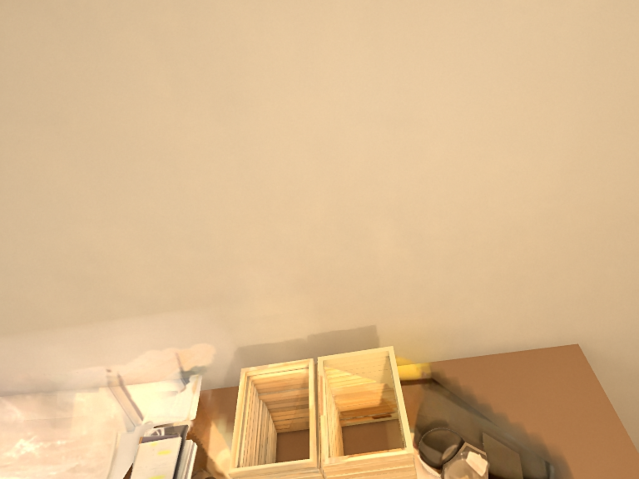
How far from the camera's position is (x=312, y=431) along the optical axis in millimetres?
1298

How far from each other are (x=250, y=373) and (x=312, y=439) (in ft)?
1.034

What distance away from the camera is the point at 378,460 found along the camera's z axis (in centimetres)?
119.4

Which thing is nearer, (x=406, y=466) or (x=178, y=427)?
(x=406, y=466)

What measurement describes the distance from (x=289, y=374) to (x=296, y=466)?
31.8 centimetres

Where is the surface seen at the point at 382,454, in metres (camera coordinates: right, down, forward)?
(0.151, 0.519, 1.189)

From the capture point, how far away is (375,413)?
1.638 metres

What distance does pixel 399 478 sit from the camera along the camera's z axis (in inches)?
49.67

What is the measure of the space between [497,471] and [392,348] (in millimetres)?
472

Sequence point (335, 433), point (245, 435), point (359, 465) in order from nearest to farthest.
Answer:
point (359, 465) → point (245, 435) → point (335, 433)

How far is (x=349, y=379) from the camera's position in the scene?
4.969ft

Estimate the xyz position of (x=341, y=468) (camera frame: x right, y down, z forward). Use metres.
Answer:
(0.055, 0.568, 1.222)

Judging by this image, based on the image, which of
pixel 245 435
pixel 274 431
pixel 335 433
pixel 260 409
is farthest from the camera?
pixel 274 431

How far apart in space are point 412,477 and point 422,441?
0.968 ft

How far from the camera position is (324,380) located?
1416 mm

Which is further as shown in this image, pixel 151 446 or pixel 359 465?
pixel 151 446

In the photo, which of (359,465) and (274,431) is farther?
(274,431)

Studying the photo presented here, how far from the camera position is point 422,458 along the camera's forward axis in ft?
4.950

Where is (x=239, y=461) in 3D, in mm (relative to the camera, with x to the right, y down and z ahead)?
(-211, 582, 1295)

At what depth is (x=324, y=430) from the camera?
1.268 metres

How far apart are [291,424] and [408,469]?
0.542 m

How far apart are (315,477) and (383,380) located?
377 millimetres

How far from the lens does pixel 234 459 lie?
127.6 cm
